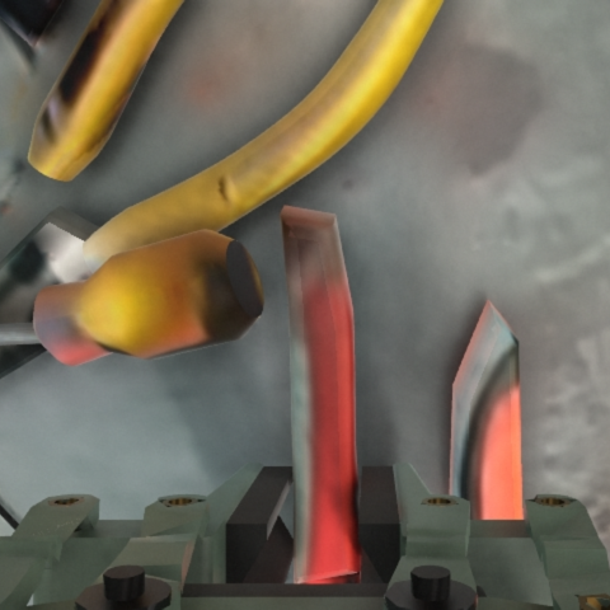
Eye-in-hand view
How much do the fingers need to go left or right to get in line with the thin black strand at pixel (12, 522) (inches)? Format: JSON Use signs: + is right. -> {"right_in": -3.3}
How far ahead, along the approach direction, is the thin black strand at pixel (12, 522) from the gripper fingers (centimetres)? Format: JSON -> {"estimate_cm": 1.8}
